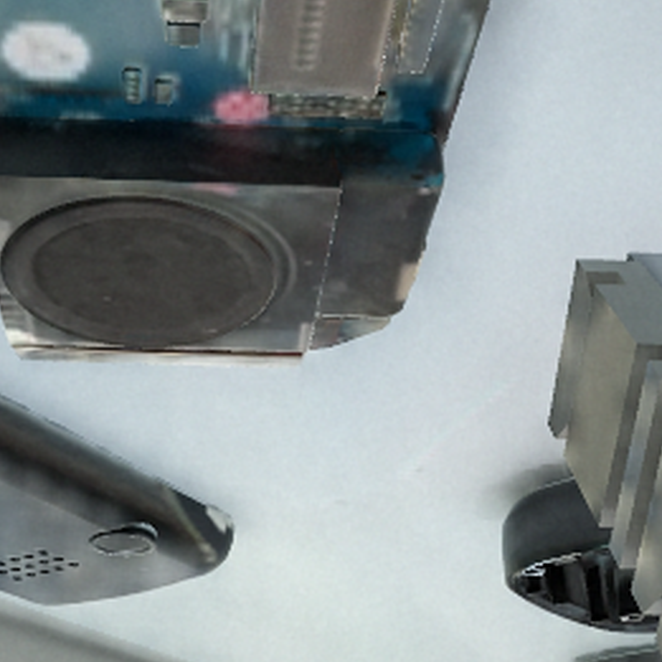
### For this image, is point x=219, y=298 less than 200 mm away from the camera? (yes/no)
yes

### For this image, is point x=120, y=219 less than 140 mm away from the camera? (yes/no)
yes

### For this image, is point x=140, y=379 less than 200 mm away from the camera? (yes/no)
yes

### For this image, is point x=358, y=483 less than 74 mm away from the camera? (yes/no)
no

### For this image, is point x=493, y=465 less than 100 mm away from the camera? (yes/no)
no

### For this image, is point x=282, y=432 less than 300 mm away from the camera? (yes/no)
yes

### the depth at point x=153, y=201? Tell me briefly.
Estimated at 94 mm.

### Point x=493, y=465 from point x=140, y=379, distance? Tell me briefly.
Roughly 53 mm.

